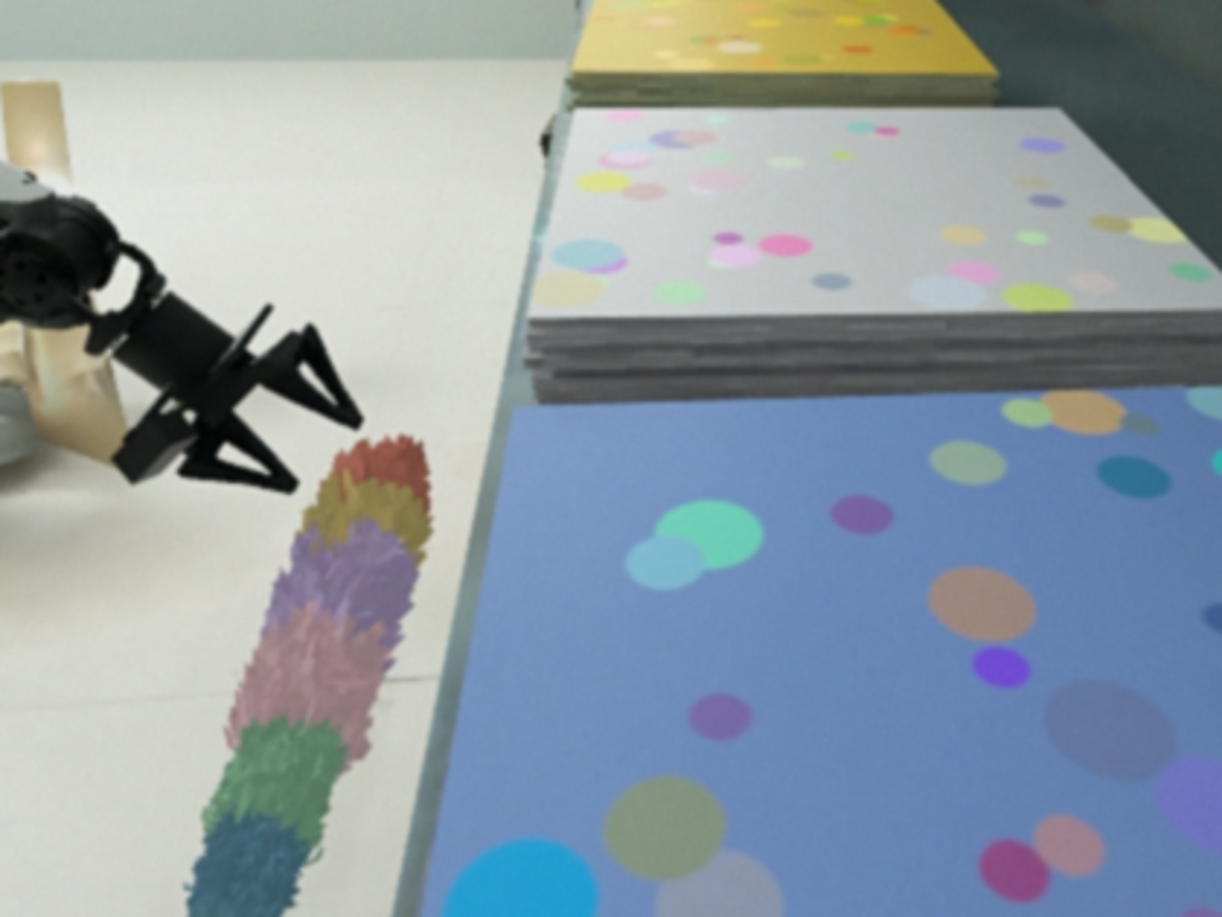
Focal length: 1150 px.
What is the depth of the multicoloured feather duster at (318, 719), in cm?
68.0
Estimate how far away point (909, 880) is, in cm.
24.9
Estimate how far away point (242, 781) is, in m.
0.641
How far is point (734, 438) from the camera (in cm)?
40.1
